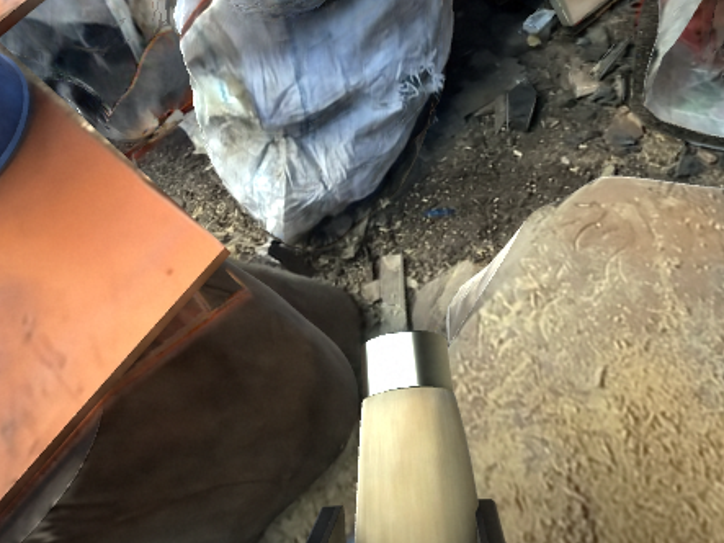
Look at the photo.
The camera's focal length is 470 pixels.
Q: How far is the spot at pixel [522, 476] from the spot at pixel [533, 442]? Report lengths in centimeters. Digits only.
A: 1.7
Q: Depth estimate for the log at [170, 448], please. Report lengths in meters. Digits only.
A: 0.219
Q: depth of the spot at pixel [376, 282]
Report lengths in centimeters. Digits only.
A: 50.4
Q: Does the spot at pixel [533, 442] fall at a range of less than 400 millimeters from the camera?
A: Yes.
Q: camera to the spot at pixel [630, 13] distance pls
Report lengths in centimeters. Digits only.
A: 60.4
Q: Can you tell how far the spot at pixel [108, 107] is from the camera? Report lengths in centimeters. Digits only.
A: 62.1
